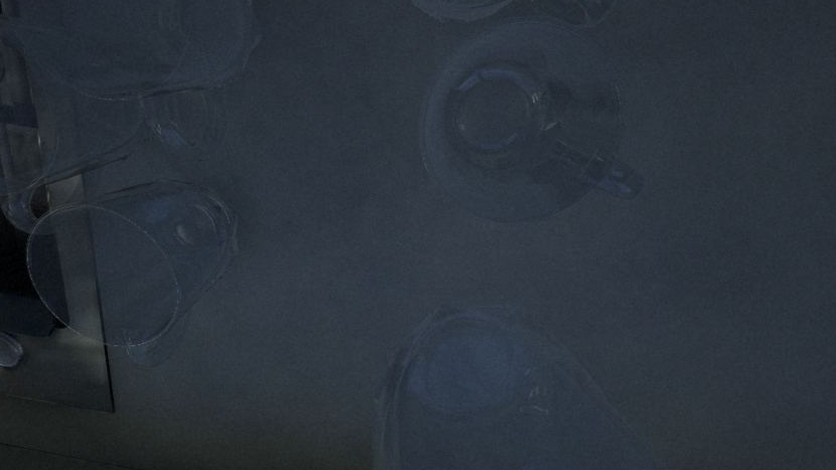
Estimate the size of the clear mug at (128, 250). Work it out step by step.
Actual span ≈ 9.2 cm
Endpoints: (75, 332), (175, 179)
Span in pixels = √((175 − 75)² + (332 − 179)²) = 183 px
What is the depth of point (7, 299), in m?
0.313
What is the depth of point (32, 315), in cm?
31.7
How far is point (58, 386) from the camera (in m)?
0.343
